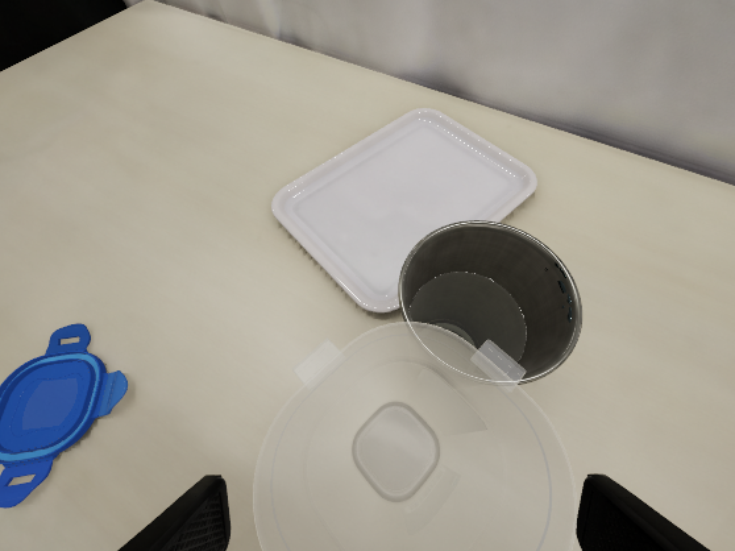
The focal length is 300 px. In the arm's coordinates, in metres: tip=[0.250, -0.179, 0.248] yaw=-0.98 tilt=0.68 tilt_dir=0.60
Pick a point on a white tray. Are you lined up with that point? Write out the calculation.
White tray: at (365, 194)
Going straight down, the gripper lands at: (392, 462)
Gap right in the picture ≈ -0.027 m
Gap up in the picture ≈ 0.263 m
Picture right, in the arm's axes = (cos(yaw), sin(yaw)) = (cos(-0.98), sin(-0.98)) = (0.557, -0.830)
Picture up, in the arm's axes = (-sin(yaw), cos(yaw)) = (0.830, 0.557)
Move = gap right × picture right + gap up × picture up = -0.027 × (0.557, -0.830) + 0.263 × (0.830, 0.557) = (0.203, 0.169) m
Goal = tip + move = (0.250, -0.179) + (0.203, 0.169) = (0.453, -0.010) m
Length of the move = √(0.203² + 0.169²) = 0.264 m
Lined up (within 0.02 m)? 0.264 ≥ 0.02, so no
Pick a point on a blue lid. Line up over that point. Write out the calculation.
Blue lid: at (29, 411)
Going straight down, the gripper lands at: (392, 462)
Gap right in the picture ≈ -0.287 m
Gap up in the picture ≈ 0.035 m
Picture right, in the arm's axes = (cos(yaw), sin(yaw)) = (cos(-0.98), sin(-0.98)) = (0.557, -0.830)
Picture up, in the arm's axes = (-sin(yaw), cos(yaw)) = (0.830, 0.557)
Move = gap right × picture right + gap up × picture up = -0.287 × (0.557, -0.830) + 0.035 × (0.830, 0.557) = (-0.131, 0.258) m
Goal = tip + move = (0.250, -0.179) + (-0.131, 0.258) = (0.119, 0.079) m
Length of the move = √((-0.131)² + 0.258²) = 0.289 m
Lined up to begin with (within 0.02 m)? 0.289 ≥ 0.02, so no
